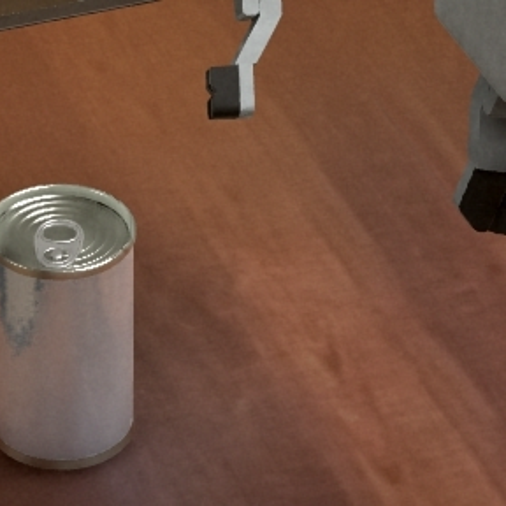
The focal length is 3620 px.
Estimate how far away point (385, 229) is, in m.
1.42
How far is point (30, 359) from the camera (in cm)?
127.2
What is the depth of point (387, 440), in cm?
131.1
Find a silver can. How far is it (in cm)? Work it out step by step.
Pixel: (37, 232)
Edge pixels: (59, 184), (59, 470)
Apparent size = 470 - 184 = 286 px
True size ≈ 10.2 cm
Depth = focal length × true size / apparent size = 3620 × 10.2 / 286 = 129.1 cm
